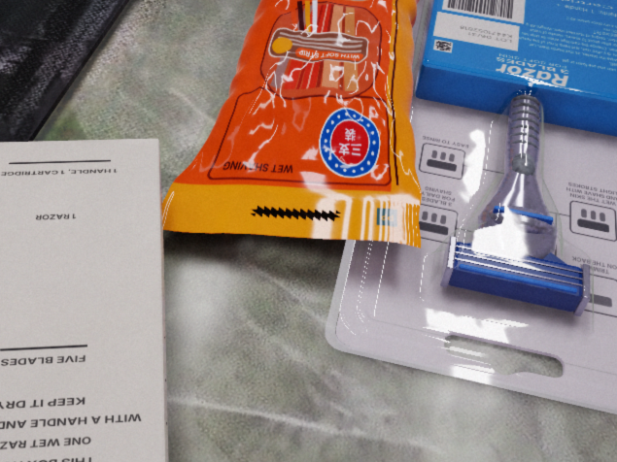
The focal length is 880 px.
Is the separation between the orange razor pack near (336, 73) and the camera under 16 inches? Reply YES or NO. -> YES
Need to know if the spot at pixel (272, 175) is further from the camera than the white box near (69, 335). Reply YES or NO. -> YES
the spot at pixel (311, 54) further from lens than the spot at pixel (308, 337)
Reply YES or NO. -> YES
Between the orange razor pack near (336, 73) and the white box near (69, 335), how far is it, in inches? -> 5.2
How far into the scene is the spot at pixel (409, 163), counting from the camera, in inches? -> 10.8
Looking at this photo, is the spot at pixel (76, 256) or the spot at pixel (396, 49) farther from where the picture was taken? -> spot at pixel (396, 49)
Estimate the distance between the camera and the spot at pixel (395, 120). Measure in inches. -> 11.0
